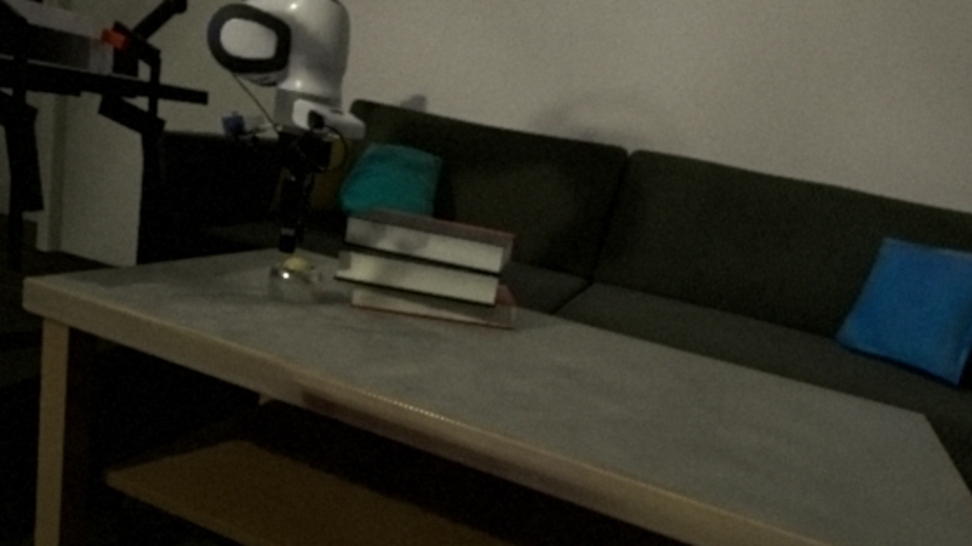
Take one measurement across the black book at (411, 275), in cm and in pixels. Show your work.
Actual size ≈ 23.1 cm
Edges: (339, 262), (495, 291)
Size in pixels = √((495 − 339)² + (291 − 262)²) = 159 px
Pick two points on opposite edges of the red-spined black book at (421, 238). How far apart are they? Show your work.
Actual size ≈ 25.4 cm
Edges: (348, 224), (511, 256)
Size in pixels = √((511 − 348)² + (256 − 224)²) = 166 px
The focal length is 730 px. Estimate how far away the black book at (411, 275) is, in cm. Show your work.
Depth = focal length × actual size / size in pixels = 730 × 23.1 / 159 = 106.1 cm
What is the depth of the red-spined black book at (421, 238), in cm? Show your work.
Depth = focal length × actual size / size in pixels = 730 × 25.4 / 166 = 111.7 cm
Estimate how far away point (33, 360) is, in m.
1.181
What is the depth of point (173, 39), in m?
2.529
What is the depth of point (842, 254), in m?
1.686
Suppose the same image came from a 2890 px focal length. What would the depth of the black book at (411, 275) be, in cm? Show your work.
Depth = focal length × actual size / size in pixels = 2890 × 23.1 / 159 = 419.9 cm
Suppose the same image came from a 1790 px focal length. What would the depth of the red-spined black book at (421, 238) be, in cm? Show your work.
Depth = focal length × actual size / size in pixels = 1790 × 25.4 / 166 = 273.9 cm
